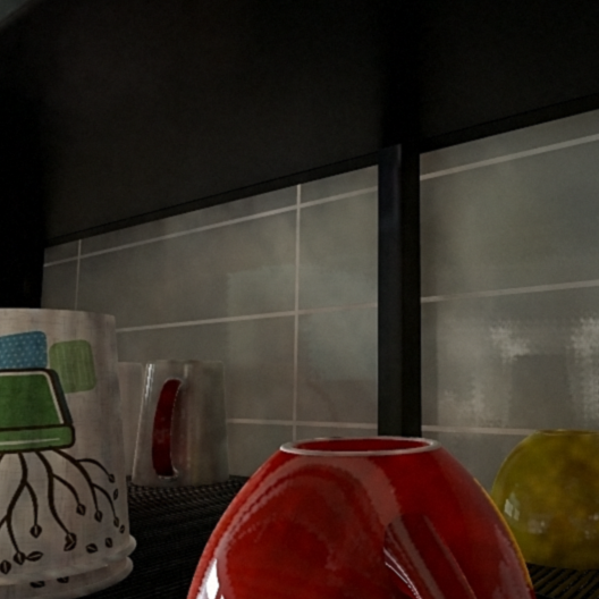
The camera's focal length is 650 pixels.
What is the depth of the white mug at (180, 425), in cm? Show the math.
Real size: about 11.1 cm
Edge pixels: (180, 359), (180, 486)
Apparent size = 486 - 359 = 127 px
Distance from the camera = focal length * real size / apparent size = 650 * 11.1 / 127 = 56.8 cm
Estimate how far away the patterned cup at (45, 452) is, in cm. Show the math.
Real size: about 11.3 cm
Edge pixels: (45, 308), (45, 579)
Apparent size = 579 - 308 = 271 px
Distance from the camera = focal length * real size / apparent size = 650 * 11.3 / 271 = 27.1 cm
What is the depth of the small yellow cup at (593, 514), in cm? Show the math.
Real size: about 7.0 cm
Edge pixels: (593, 431), (593, 570)
Apparent size = 570 - 431 = 139 px
Distance from the camera = focal length * real size / apparent size = 650 * 7.0 / 139 = 32.7 cm
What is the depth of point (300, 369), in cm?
60.8
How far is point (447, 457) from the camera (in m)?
0.164
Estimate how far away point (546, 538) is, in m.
0.321
